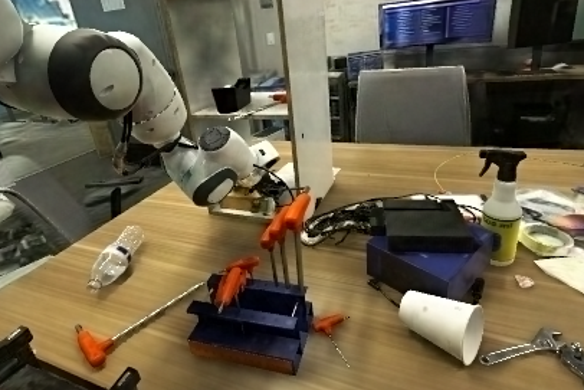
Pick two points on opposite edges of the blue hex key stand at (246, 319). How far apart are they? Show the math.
True size ≈ 21.6 cm
Edges: (188, 306), (308, 333)
Apparent size = √((308 − 188)² + (333 − 306)²) = 123 px
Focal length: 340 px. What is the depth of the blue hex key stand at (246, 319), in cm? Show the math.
Depth = focal length × true size ÷ apparent size = 340 × 21.6 ÷ 123 = 59.7 cm
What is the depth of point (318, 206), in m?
1.016
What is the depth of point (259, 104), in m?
0.947
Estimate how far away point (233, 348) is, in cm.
54.8
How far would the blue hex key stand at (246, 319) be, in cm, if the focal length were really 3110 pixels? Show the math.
Depth = focal length × true size ÷ apparent size = 3110 × 21.6 ÷ 123 = 546.1 cm
